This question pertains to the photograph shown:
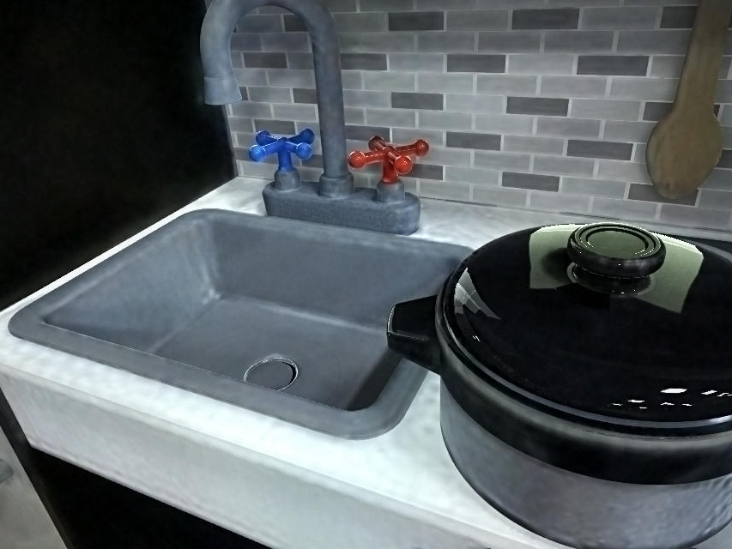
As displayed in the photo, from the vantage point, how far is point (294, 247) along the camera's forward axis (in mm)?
426

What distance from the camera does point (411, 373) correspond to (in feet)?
0.880

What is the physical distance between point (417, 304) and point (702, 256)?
10.8cm

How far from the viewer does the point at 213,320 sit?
0.450m

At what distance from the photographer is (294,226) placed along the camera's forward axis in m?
0.423

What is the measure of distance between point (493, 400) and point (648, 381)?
4.5 cm

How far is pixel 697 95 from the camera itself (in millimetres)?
339

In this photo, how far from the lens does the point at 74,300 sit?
14.13 inches

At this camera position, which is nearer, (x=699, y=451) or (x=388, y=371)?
(x=699, y=451)

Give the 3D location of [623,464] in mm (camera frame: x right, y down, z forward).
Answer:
(74, 55, 159)

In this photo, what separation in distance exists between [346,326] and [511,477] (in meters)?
0.254

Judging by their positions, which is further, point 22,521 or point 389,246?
point 22,521

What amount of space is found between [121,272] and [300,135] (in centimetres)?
16.7

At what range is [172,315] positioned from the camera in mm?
434

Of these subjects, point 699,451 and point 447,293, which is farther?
point 447,293

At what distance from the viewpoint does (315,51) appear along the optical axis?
369 mm

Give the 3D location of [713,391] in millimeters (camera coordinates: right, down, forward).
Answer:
(96, 32, 152)

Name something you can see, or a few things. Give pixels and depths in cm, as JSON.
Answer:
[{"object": "red cross tap handle", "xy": [391, 159], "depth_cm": 37.9}, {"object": "grey pot", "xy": [595, 504], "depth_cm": 17.3}, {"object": "blue cross tap handle", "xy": [285, 145], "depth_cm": 41.9}, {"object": "black pot lid", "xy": [620, 346], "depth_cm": 16.4}, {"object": "sink basin", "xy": [323, 290], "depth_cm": 43.2}, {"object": "wooden utensil", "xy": [669, 162], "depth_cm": 36.5}]
